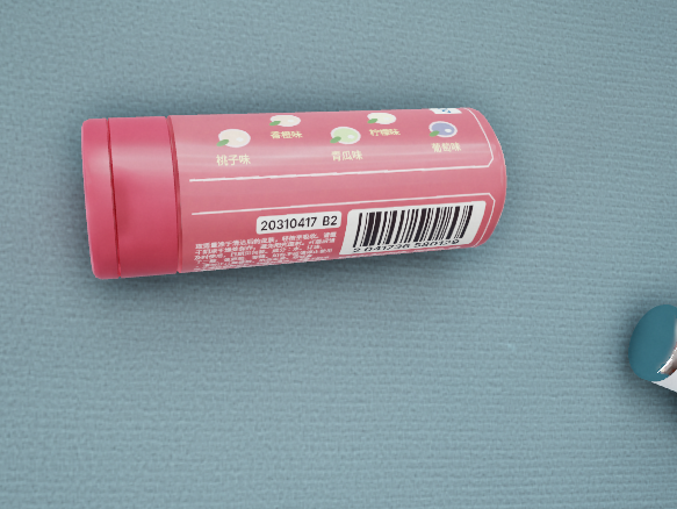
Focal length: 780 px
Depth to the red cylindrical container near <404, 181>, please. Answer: It's roughly 16.7 centimetres from the lens.
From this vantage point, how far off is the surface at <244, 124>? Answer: Its depth is about 16.4 centimetres.
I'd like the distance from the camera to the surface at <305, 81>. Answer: The camera is 19.7 centimetres from the surface at <305, 81>.
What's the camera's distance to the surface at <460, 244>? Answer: Somewhere near 18.3 centimetres.
